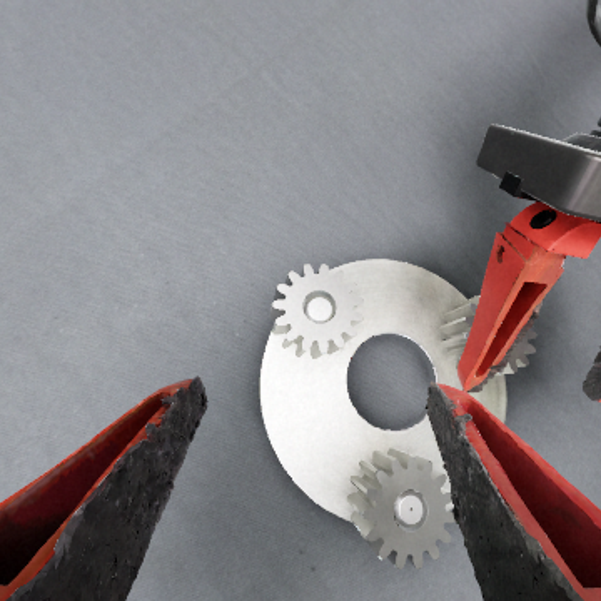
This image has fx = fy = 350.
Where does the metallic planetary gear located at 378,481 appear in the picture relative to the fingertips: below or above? The metallic planetary gear located at 378,481 appears below the fingertips in the picture.
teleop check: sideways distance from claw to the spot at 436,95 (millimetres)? Maybe 77 millimetres to the right.
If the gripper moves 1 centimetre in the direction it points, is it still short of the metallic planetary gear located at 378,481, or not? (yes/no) Yes.
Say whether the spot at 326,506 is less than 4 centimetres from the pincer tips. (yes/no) No.
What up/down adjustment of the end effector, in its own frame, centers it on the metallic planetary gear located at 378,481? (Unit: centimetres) You'd move 6.0 centimetres down.
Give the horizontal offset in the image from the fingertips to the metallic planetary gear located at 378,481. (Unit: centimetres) 2.2 centimetres to the right, more or less.
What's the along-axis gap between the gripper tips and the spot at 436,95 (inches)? Something like 8.1 inches.
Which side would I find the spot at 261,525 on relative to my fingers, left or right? Easy: left.
